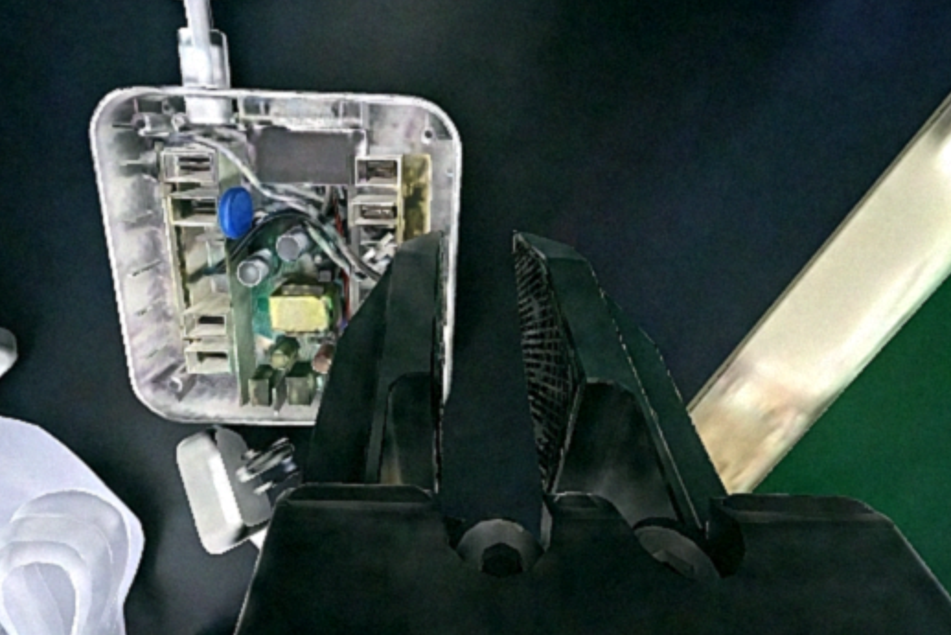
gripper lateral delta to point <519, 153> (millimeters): 18 right
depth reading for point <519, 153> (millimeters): 151
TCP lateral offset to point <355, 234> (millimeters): 35 left
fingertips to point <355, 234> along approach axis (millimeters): 33
